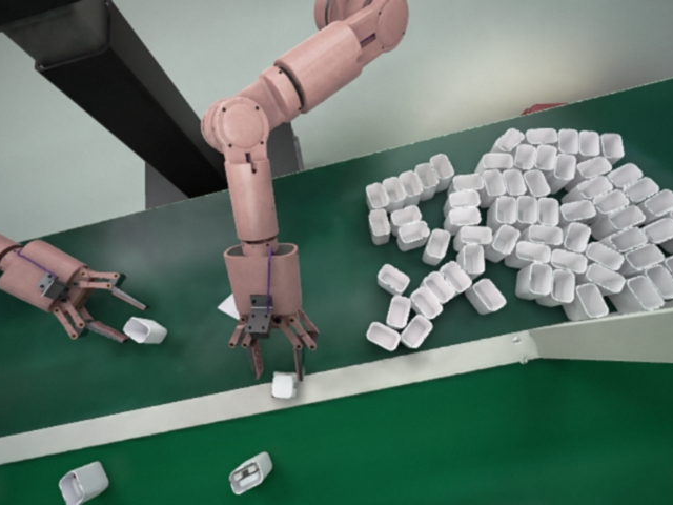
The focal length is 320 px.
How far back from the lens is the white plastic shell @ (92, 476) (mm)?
About 455 mm.
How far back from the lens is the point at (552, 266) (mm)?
About 450 mm.
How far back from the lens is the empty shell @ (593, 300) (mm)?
About 444 mm.
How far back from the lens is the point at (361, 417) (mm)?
About 464 mm.
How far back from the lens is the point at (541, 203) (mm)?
About 493 mm.
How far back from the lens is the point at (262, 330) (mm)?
About 365 mm.
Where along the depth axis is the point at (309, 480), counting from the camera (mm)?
About 447 mm.
